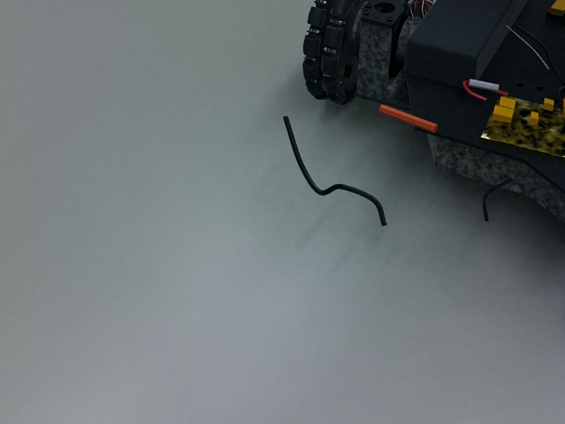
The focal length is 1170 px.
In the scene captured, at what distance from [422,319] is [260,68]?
49.4cm

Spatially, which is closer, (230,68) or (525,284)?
(525,284)

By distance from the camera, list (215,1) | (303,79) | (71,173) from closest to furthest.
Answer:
(71,173)
(303,79)
(215,1)

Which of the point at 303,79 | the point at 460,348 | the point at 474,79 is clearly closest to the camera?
the point at 460,348

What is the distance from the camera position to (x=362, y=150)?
1.41 metres

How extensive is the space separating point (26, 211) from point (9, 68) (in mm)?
299

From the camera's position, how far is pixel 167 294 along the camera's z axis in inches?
47.74

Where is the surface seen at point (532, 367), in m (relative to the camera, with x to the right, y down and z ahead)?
(0.245, 0.152, 1.142)

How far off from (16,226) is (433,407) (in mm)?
504

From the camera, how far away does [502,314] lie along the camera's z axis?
3.930 feet

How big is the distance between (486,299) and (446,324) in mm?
59

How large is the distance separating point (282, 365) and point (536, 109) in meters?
0.38

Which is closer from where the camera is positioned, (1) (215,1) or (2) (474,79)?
(2) (474,79)

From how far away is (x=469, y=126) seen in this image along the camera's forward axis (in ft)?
4.01

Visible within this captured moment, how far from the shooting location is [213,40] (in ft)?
5.23

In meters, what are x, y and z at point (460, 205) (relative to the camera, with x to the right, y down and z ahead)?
(0.203, -0.008, 1.332)

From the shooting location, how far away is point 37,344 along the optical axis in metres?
1.16

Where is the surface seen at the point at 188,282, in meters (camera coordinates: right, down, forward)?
(-0.099, 0.074, 1.228)

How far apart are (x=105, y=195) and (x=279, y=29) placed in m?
0.42

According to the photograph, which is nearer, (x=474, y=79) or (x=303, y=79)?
(x=474, y=79)

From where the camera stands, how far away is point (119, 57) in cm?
155.9

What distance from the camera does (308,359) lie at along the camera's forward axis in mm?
1146

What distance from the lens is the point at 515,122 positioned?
121.5 cm
